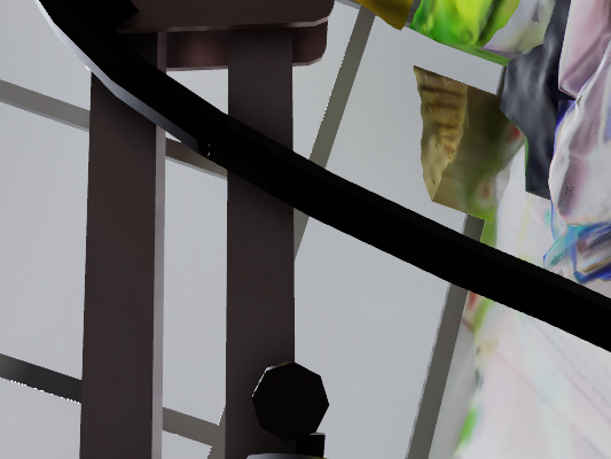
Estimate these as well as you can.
### I'd like the distance from the camera to point (218, 158). (in inches)
3.4 inches

### Determine whether point (108, 130) is positioned at a distance of less than 2 inches from the camera. Write 1 for yes and 0 for no.
0

### What depth would a depth sensor at the camera report for point (587, 162)? (in inches)
28.4 inches

### So how far away from us is the black power cord at (194, 115) in this picture? (in inches)
3.4 inches

